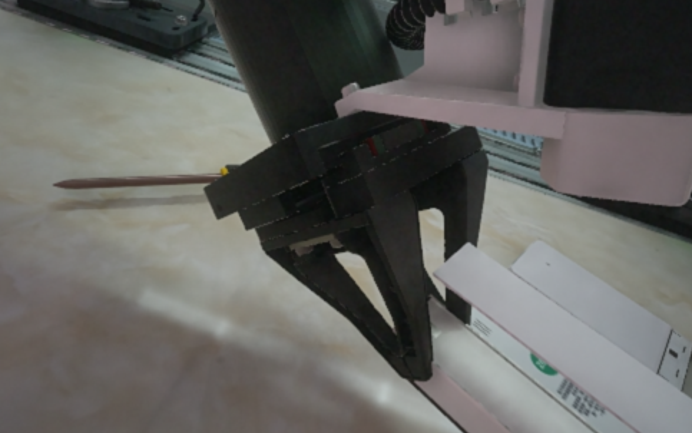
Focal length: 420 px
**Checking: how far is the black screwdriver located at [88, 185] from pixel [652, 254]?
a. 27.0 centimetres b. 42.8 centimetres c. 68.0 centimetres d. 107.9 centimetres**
b

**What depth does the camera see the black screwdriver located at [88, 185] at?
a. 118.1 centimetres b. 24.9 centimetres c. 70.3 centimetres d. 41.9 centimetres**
b

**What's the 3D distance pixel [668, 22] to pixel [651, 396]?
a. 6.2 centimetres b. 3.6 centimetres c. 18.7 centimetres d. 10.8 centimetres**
d

